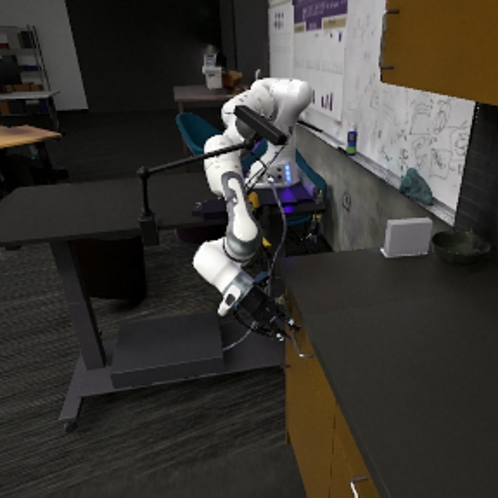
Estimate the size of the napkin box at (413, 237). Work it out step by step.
True span ≈ 14.2 cm
Endpoints: (386, 237), (430, 237)
Span in pixels = 430 - 386 = 44 px
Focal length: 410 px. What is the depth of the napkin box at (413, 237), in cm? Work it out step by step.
Distance = focal length · true span / span in pixels = 410 · 14.2 / 44 = 132.3 cm
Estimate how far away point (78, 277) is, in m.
1.668
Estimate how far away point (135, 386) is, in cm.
176.9
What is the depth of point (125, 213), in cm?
146.4
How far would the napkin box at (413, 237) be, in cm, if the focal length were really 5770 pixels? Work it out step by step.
Distance = focal length · true span / span in pixels = 5770 · 14.2 / 44 = 1862.1 cm
